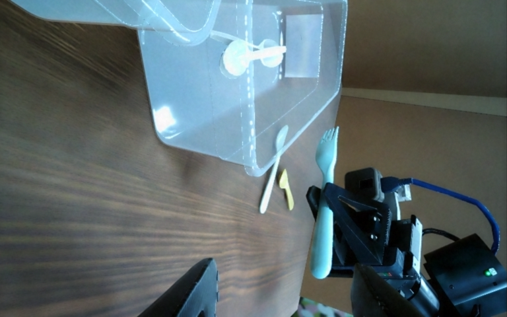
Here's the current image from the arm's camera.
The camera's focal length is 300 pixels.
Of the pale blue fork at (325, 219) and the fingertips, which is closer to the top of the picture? the pale blue fork at (325, 219)
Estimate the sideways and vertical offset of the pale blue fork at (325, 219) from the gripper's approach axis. right: 4.4 centimetres; down: 8.7 centimetres
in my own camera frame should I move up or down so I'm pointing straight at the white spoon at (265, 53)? up
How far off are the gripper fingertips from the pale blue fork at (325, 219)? 18.6 centimetres
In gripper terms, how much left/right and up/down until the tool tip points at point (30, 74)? left: 13.8 centimetres; up: 4.9 centimetres
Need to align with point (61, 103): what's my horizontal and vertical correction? left: 13.3 centimetres; up: 3.1 centimetres
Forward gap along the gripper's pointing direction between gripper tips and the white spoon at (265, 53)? 31.7 centimetres
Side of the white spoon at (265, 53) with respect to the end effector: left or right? left
